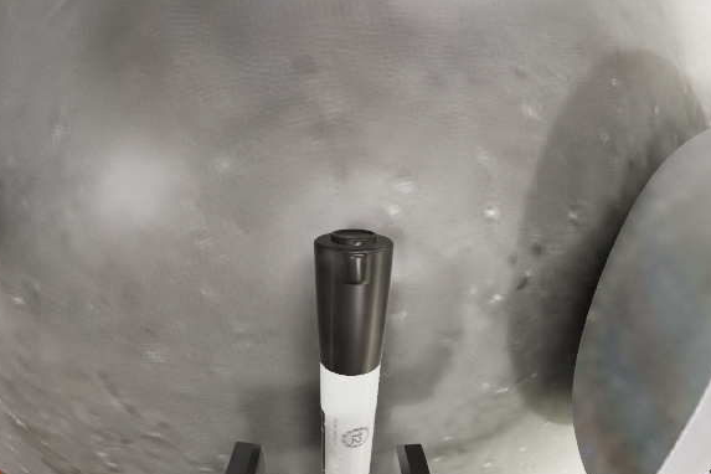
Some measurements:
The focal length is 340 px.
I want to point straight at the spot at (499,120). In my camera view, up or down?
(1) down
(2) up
(2)
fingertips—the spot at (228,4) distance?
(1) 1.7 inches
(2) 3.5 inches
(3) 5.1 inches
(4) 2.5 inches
(3)
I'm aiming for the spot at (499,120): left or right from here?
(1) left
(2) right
(2)
